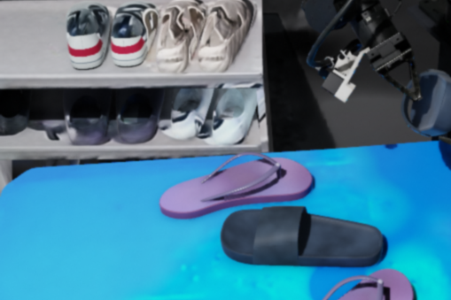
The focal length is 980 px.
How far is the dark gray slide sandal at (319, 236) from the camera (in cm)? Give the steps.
Physical size ≈ 25.6 cm
Edge pixels: (220, 234), (382, 238)
Apparent size = √((382 - 220)² + (238 - 234)²) = 162 px
Depth = focal length × physical size / apparent size = 980 × 25.6 / 162 = 154.9 cm
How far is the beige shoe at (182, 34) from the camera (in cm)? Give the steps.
Physical size ≈ 8.4 cm
Edge pixels: (159, 30), (199, 38)
Apparent size = √((199 - 159)² + (38 - 30)²) = 41 px
Depth = focal length × physical size / apparent size = 980 × 8.4 / 41 = 200.8 cm
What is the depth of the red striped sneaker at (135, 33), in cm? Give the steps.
Physical size ≈ 8.9 cm
Edge pixels: (111, 29), (153, 37)
Apparent size = √((153 - 111)² + (37 - 29)²) = 43 px
Depth = focal length × physical size / apparent size = 980 × 8.9 / 43 = 202.8 cm
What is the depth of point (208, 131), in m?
2.130
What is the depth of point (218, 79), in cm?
190.9
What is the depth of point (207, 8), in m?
2.141
